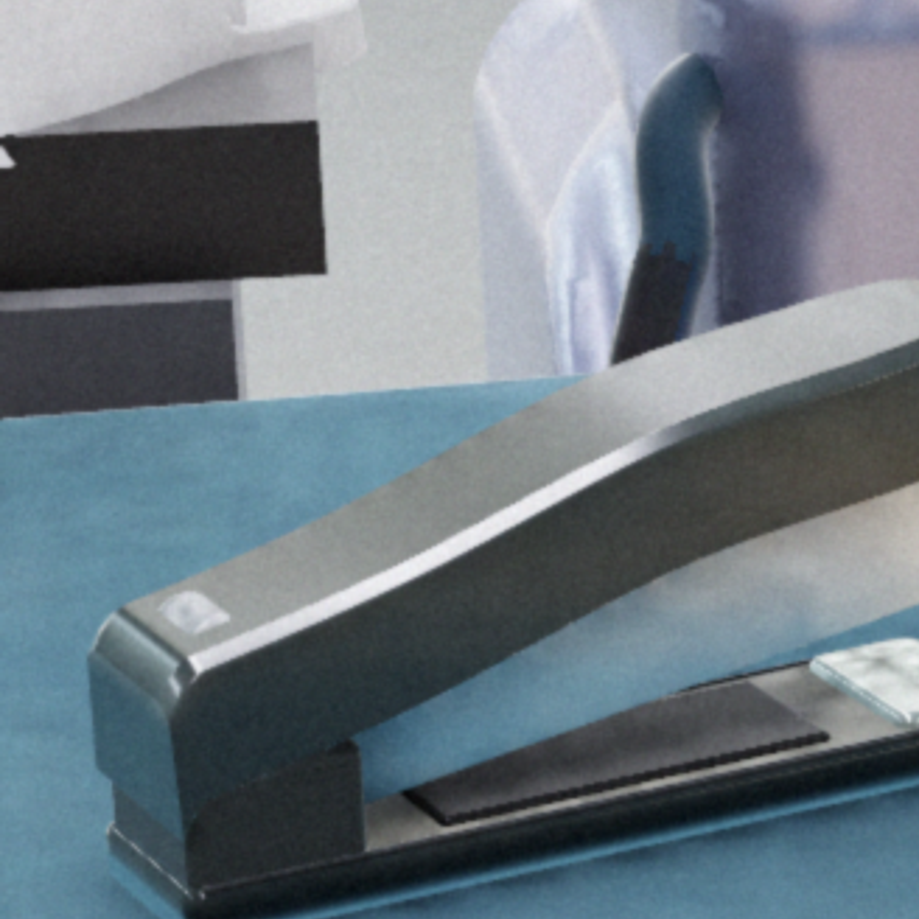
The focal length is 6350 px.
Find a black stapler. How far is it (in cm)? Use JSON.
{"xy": [682, 508], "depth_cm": 76.5}
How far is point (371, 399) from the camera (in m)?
0.942
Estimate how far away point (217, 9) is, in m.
1.028
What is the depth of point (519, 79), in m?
1.310
